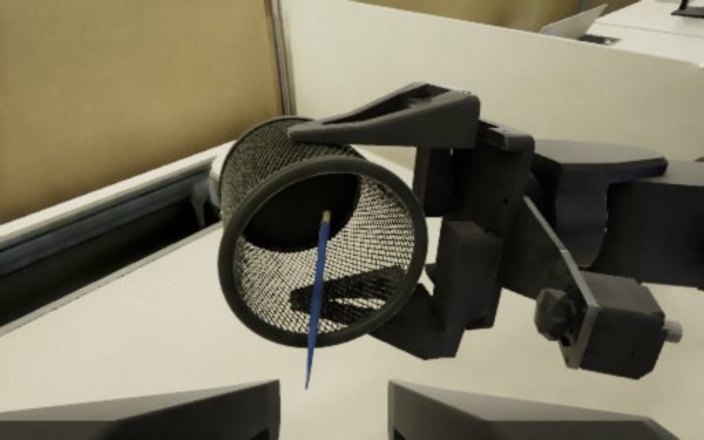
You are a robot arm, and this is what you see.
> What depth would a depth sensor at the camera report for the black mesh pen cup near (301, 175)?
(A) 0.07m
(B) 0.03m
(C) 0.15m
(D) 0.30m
(C) 0.15m
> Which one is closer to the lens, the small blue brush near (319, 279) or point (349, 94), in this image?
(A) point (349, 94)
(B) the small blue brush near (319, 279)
(B) the small blue brush near (319, 279)
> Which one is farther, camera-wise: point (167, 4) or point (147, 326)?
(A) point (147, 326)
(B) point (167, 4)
(B) point (167, 4)
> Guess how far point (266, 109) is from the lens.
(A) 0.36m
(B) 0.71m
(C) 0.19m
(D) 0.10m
(B) 0.71m
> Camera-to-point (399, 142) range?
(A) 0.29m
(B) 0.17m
(B) 0.17m
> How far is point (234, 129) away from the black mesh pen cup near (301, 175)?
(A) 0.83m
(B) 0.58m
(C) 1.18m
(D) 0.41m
(B) 0.58m
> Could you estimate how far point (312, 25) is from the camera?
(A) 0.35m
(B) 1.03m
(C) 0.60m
(C) 0.60m
